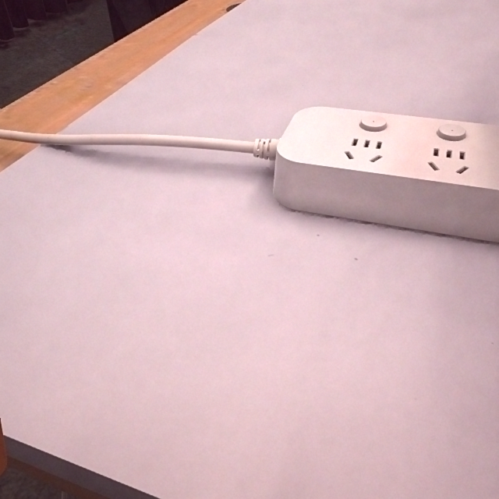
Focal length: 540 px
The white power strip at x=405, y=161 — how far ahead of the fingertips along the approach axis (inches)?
About 8.6 in along the axis.
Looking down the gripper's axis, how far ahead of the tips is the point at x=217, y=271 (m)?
Something like 0.190 m.
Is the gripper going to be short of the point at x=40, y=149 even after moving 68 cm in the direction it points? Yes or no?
No.
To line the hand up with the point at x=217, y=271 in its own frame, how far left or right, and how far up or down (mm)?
Move 22 mm left and 41 mm down.
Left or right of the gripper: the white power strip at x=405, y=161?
Right.
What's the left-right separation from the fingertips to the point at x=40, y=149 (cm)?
That's 14.6 cm left.
